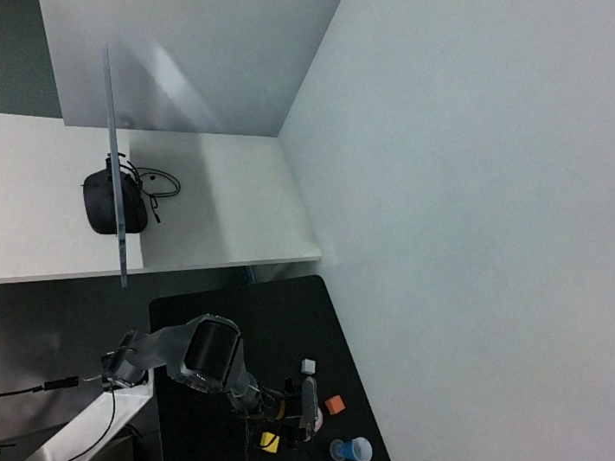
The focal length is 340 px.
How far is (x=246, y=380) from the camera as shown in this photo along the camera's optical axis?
0.59 metres

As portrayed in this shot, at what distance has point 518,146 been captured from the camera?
2.131 ft

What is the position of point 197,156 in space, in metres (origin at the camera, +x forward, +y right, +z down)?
(1.225, -0.425, -0.282)

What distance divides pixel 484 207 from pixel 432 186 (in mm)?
129

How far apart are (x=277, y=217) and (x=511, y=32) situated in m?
0.83

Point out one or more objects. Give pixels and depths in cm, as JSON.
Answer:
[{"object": "blue cup", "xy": [352, 451], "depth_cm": 86.0}]

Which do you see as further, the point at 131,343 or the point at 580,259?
the point at 131,343

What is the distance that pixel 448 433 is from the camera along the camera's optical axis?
2.754ft

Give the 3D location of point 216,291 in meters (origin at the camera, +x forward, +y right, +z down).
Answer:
(1.036, -0.292, 0.191)

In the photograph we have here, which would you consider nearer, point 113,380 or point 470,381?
point 113,380

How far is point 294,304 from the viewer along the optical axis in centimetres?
113.0

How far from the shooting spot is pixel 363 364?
1.08 metres

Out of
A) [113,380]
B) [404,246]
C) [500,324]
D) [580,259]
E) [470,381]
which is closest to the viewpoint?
[580,259]

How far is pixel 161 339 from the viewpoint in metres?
0.50

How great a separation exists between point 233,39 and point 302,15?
230mm

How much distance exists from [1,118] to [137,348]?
98.8cm

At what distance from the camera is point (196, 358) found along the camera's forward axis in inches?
18.68

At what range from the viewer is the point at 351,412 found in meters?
1.03
